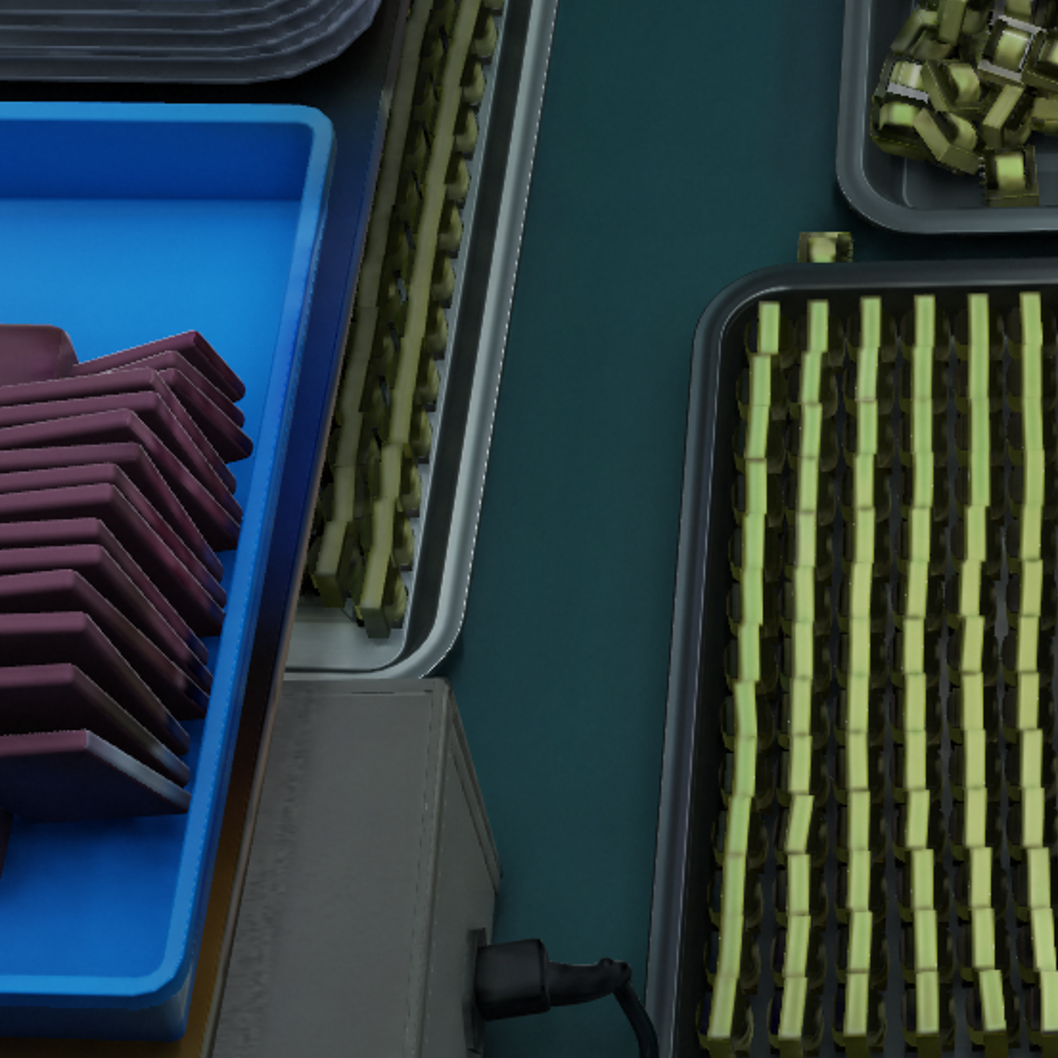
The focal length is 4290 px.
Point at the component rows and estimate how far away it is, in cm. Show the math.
Pixel: (924, 907)
Edge pixels: (724, 669), (1052, 690)
Apparent size = sqrt((1052 - 724)**2 + (690 - 669)**2) = 329 px
True size ~ 12.0 cm
Depth = focal length * true size / apparent size = 4290 * 12.0 / 329 = 156.5 cm
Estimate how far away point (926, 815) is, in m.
1.528
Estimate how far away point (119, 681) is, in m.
1.072
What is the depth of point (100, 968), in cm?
110.6
